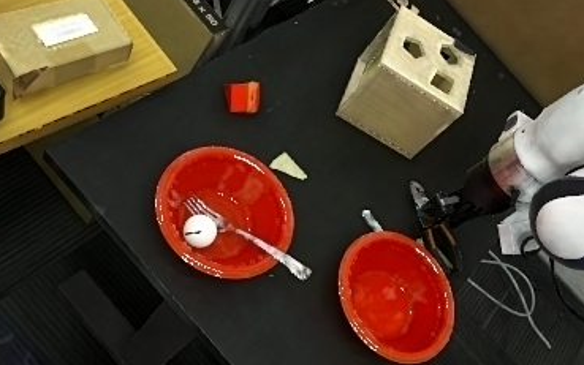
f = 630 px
- Identify the one closer to the camera: the wooden shape sorter cube at [428, 92] or the fork at [293, 264].
A. the fork
B. the wooden shape sorter cube
- A. the fork
- Identify the one closer to the camera: the red bowl at [391, 305] or the surface at [19, 282].
A. the surface at [19, 282]
B. the red bowl at [391, 305]
- B. the red bowl at [391, 305]
- Identify the one closer to the camera: the small brown cardboard box at [75, 27] or the surface at [358, 193].
A. the small brown cardboard box at [75, 27]
B. the surface at [358, 193]
- A. the small brown cardboard box at [75, 27]
- Identify the one closer to the camera: the surface at [285, 150] or the surface at [540, 313].
A. the surface at [285, 150]
B. the surface at [540, 313]
- A. the surface at [285, 150]
- Identify the one closer to the camera: the surface at [420, 233] or the surface at [488, 59].
A. the surface at [488, 59]
B. the surface at [420, 233]
- B. the surface at [420, 233]
- What's the camera depth reading for the surface at [3, 220]?
A. 80 in
B. 56 in
- B. 56 in
- How far is the surface at [285, 150] from the fork at [293, 264]?
A. 4 in
B. 16 in
C. 8 in
- C. 8 in
